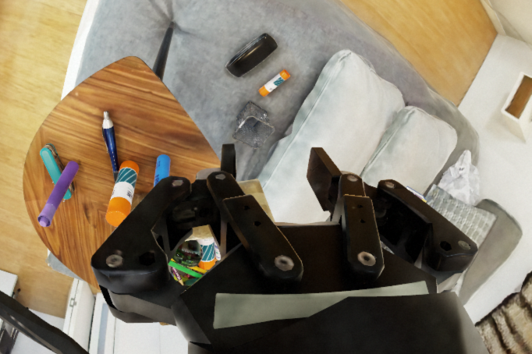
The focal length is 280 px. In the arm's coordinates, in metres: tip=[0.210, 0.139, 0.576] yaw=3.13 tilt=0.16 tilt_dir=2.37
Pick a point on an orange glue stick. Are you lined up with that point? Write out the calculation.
Orange glue stick: pixel (122, 186)
Spot straight below the gripper: (207, 29)
Gap right in the image ≈ -0.136 m
Gap up in the image ≈ -0.120 m
Image right, in the arm's axes = (cos(yaw), sin(yaw)) = (cos(3.13), sin(3.13)) = (-1.000, 0.012)
Image up, in the arm's axes = (-sin(yaw), cos(yaw)) = (-0.012, -1.000)
Move = gap right × image right + gap up × image up = -0.136 × (-1.000, 0.012) + (-0.120) × (-0.012, -1.000) = (0.137, 0.118) m
Target = tip + move = (0.210, 0.139) + (0.137, 0.118) = (0.347, 0.257) m
Length of the move = √(0.137² + 0.118²) = 0.181 m
Lined up (within 0.02 m)? 0.181 ≥ 0.02, so no
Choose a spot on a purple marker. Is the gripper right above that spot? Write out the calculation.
Purple marker: pixel (66, 178)
Spot straight below the gripper: (207, 29)
Gap right in the image ≈ -0.218 m
Gap up in the image ≈ -0.118 m
Image right, in the arm's axes = (cos(yaw), sin(yaw)) = (cos(3.13), sin(3.13)) = (-1.000, 0.012)
Image up, in the arm's axes = (-sin(yaw), cos(yaw)) = (-0.012, -1.000)
Move = gap right × image right + gap up × image up = -0.218 × (-1.000, 0.012) + (-0.118) × (-0.012, -1.000) = (0.219, 0.115) m
Target = tip + move = (0.210, 0.139) + (0.219, 0.115) = (0.429, 0.254) m
Length of the move = √(0.219² + 0.115²) = 0.247 m
Lined up (within 0.02 m)? 0.247 ≥ 0.02, so no
